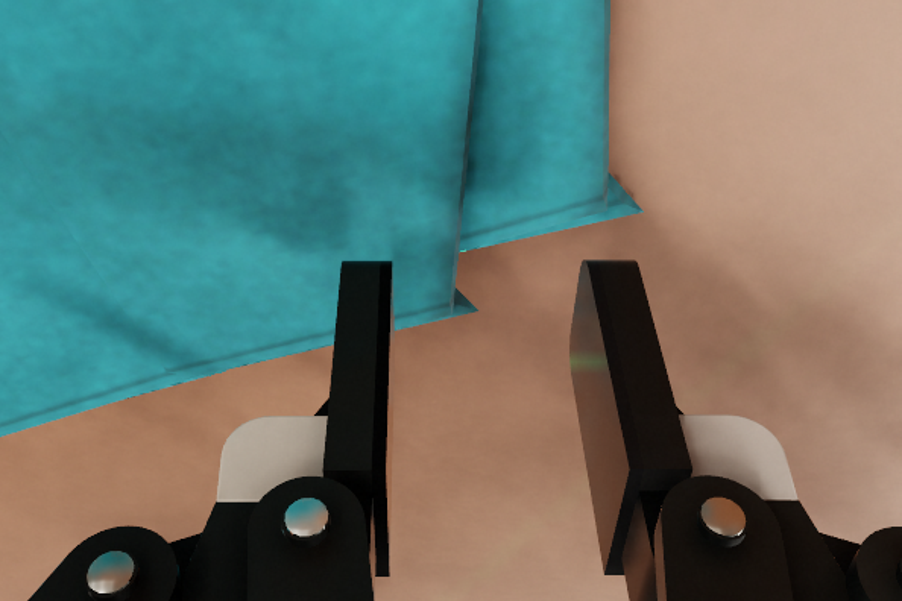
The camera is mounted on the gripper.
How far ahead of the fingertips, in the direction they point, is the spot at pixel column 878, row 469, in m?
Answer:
0.054 m
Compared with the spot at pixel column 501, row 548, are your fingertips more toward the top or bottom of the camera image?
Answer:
Top
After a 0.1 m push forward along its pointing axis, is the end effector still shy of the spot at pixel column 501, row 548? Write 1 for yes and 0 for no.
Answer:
0
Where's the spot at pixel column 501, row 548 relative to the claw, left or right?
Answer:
Right
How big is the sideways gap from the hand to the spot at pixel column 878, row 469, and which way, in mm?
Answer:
Right: 116 mm
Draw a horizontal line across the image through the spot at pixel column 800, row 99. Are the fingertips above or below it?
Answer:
Below
